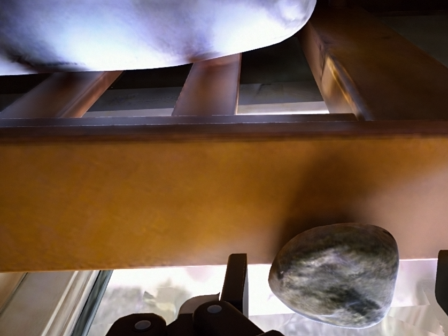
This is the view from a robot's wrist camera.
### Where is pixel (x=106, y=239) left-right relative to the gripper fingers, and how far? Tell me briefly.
Around 4 in to the left.

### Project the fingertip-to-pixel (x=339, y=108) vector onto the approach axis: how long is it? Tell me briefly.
4 in or so.

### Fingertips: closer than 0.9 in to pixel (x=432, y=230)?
no

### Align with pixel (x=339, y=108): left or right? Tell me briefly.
Pretty sure it's right.

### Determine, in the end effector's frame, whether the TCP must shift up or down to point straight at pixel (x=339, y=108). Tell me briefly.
Move up.

